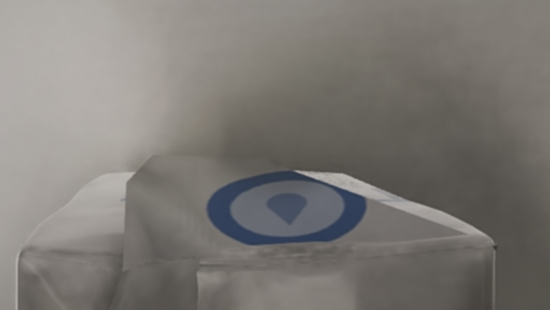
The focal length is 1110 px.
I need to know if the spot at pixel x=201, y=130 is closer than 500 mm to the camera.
Yes
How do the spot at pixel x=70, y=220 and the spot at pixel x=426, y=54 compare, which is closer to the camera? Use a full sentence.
Of the spot at pixel x=70, y=220 and the spot at pixel x=426, y=54, the shallower in depth is the spot at pixel x=70, y=220.
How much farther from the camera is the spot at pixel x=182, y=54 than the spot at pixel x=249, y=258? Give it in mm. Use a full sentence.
The distance from the camera to the spot at pixel x=182, y=54 exceeds that to the spot at pixel x=249, y=258 by 118 mm.
